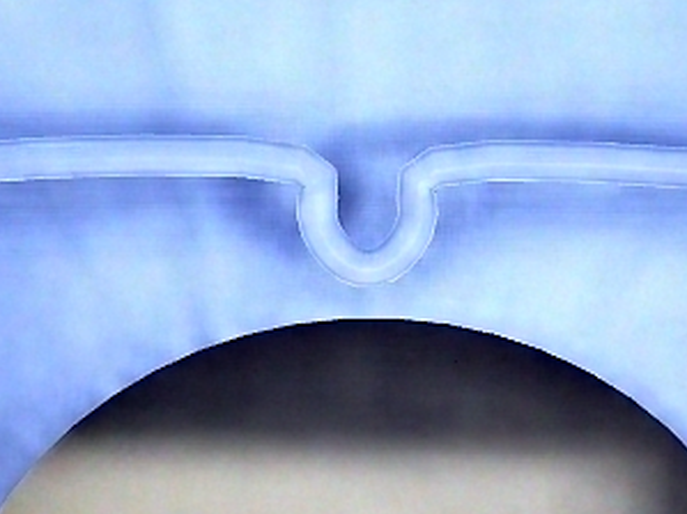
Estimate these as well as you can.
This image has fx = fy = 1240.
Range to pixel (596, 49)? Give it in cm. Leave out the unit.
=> 7.8
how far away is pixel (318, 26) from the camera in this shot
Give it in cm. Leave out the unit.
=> 7.9
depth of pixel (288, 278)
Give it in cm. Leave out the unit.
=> 8.0
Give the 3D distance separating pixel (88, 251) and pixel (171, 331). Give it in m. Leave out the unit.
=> 0.007
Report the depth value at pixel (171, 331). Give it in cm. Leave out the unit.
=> 8.1
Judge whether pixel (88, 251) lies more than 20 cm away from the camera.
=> no
